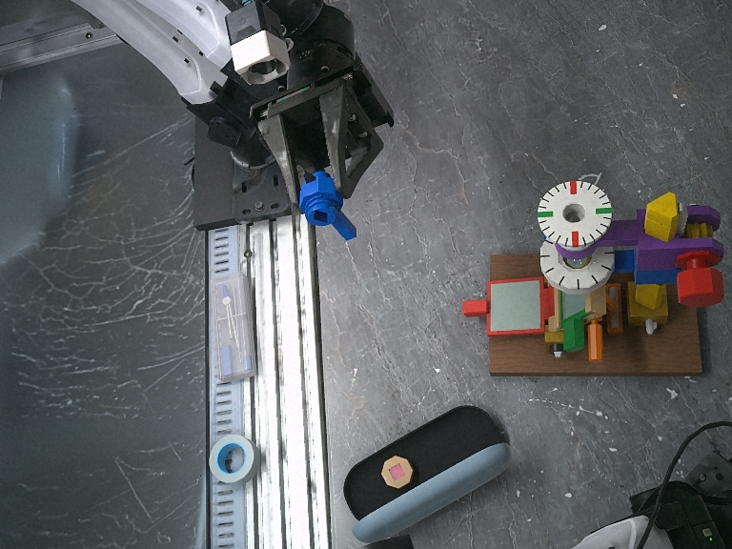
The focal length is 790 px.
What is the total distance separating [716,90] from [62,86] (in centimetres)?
87.2

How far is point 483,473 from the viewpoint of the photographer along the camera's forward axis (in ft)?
2.38

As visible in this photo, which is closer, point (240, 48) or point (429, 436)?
point (240, 48)

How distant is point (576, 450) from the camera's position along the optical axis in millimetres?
776

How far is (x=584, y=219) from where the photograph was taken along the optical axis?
610 millimetres

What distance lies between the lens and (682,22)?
0.93 meters

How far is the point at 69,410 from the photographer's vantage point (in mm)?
931

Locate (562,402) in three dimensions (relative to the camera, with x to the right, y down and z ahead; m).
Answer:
(0.199, 0.129, 0.797)

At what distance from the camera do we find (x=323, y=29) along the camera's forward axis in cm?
66.8

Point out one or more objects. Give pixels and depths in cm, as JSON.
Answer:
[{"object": "blue hexagonal connector", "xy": [319, 210], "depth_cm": 56.8}, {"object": "red octagonal knob", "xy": [698, 286], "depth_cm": 61.0}, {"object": "white flanged cylinder", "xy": [567, 221], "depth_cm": 61.3}, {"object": "open glasses case", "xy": [458, 443], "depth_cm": 80.2}, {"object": "mirror", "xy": [516, 299], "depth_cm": 81.4}]

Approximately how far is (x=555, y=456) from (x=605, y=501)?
0.204 ft

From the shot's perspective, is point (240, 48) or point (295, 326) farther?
point (295, 326)

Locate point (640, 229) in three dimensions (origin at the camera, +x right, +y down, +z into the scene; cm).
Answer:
(22.0, -3.6, 63.3)

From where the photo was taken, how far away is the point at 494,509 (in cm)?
77.4

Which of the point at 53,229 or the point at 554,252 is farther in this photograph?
the point at 53,229

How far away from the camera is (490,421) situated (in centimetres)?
79.4

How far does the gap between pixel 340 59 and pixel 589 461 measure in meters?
0.45

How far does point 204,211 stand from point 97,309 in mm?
179
